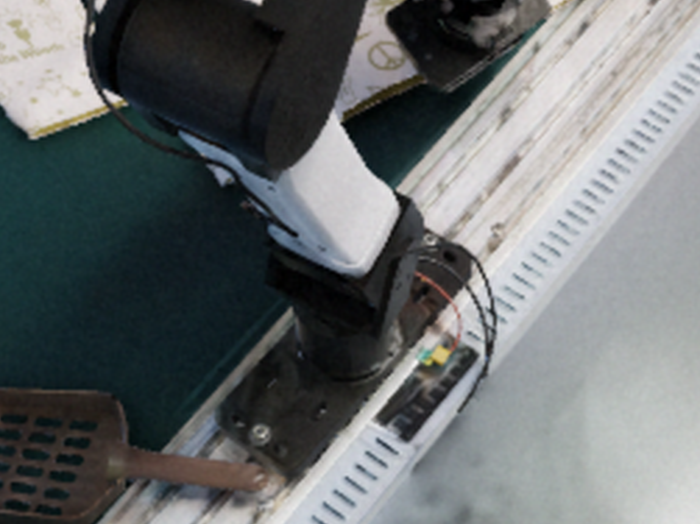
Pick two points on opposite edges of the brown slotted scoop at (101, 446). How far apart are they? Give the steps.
Actual size ≈ 8.2 cm
Edges: (99, 515), (103, 393)
Apparent size = √((103 − 99)² + (515 − 393)²) = 122 px
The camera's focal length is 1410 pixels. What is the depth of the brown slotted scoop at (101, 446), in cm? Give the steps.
Depth = focal length × actual size / apparent size = 1410 × 8.2 / 122 = 94.8 cm
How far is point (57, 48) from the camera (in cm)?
107.5
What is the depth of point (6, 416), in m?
0.94
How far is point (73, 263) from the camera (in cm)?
100.0
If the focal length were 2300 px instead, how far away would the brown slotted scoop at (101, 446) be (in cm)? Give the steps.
Depth = focal length × actual size / apparent size = 2300 × 8.2 / 122 = 154.6 cm
